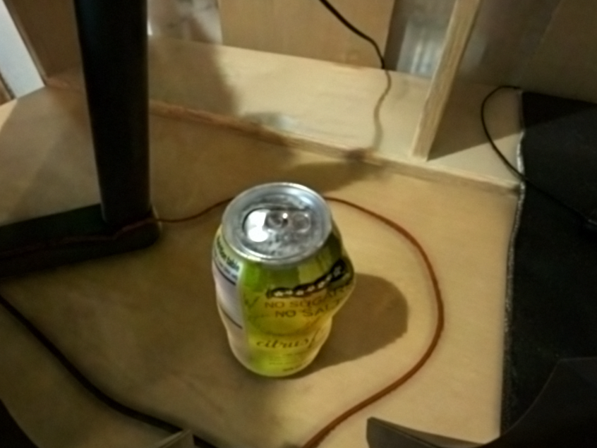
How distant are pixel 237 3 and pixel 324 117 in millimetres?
315

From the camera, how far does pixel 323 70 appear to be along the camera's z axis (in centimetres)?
56.0

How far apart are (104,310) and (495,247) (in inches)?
13.21

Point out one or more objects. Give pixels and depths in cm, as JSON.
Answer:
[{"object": "yellow soda can", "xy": [274, 239], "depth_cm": 15.9}, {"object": "orange cable", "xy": [432, 344], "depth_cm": 24.5}, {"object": "dark cable", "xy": [73, 370], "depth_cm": 21.7}]

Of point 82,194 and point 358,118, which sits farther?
point 358,118

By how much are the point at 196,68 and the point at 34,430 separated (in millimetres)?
534

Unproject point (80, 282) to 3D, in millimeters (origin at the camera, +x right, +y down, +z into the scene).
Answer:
(-184, 49, 271)

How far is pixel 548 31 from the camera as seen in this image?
46.1 centimetres

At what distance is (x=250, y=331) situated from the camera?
0.182 m

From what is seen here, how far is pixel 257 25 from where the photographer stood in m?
0.593

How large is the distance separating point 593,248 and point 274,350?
298mm

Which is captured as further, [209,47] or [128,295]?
[209,47]

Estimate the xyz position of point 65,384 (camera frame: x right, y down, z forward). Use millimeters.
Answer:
(-156, 107, 215)

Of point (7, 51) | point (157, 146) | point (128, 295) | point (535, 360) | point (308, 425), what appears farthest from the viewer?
point (7, 51)

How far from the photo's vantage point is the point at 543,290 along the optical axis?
0.282 m

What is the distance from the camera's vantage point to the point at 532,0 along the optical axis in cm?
47.3

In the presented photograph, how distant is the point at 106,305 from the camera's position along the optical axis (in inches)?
10.11

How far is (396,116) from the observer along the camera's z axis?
1.477 ft
